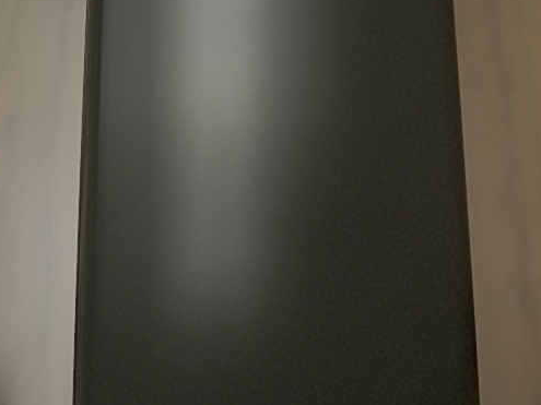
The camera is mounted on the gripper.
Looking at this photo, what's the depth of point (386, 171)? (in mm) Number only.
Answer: 75
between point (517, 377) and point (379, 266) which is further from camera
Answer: point (517, 377)
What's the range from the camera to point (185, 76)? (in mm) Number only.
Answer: 76
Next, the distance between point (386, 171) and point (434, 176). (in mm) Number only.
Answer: 4
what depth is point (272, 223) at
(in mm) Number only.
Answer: 74
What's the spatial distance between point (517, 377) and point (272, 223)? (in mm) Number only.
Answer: 54
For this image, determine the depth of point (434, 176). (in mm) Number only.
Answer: 75
